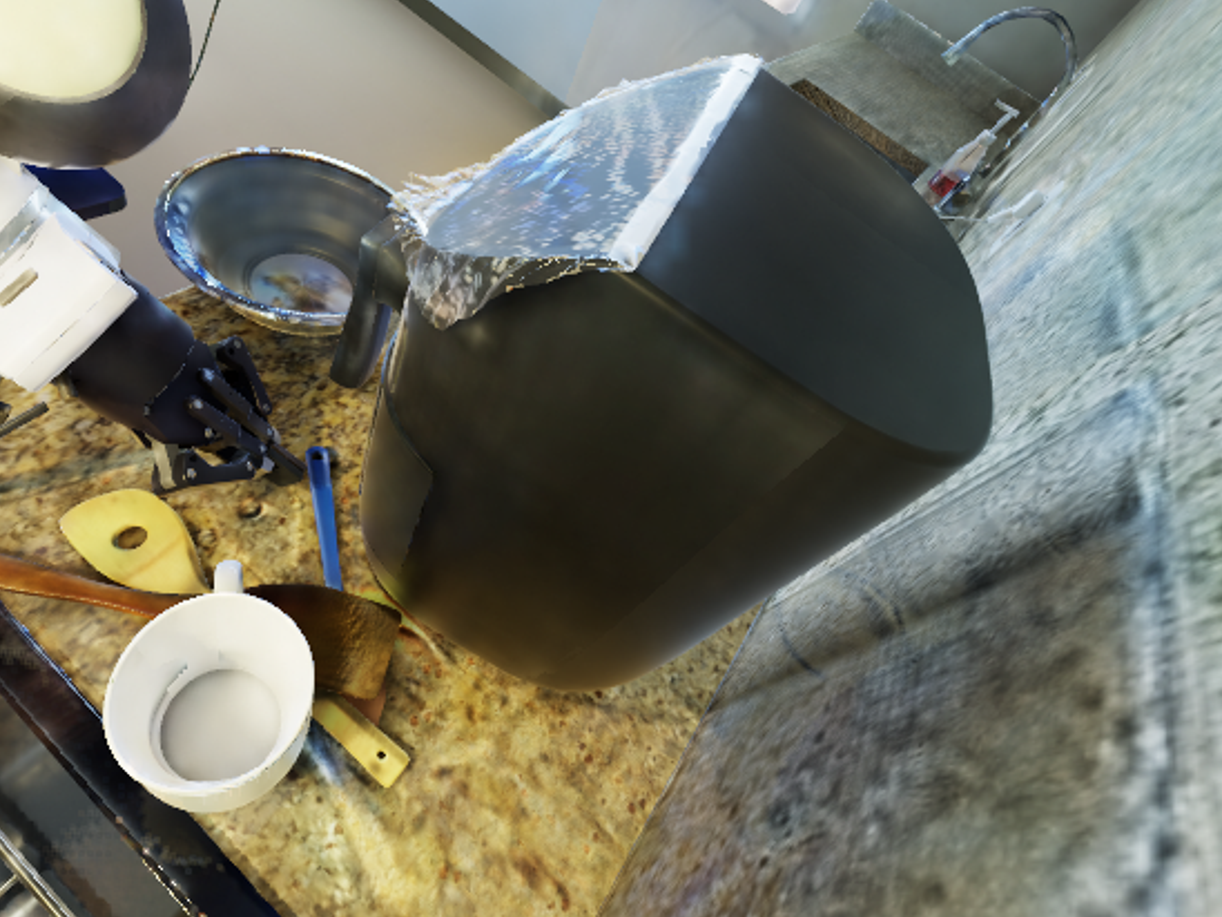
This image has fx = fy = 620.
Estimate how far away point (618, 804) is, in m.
0.458
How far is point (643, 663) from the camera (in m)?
0.407
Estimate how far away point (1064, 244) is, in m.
0.628
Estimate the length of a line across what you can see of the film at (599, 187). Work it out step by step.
Physical size ≈ 16.4 cm
Edges: (408, 271), (720, 135)
Apparent size = sqrt((720 - 408)^2 + (271 - 135)^2) = 340 px
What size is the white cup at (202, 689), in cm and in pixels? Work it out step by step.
Physical size ≈ 8.8 cm
Edges: (142, 630), (274, 761)
Apparent size = sqrt((274 - 142)^2 + (761 - 630)^2) = 186 px
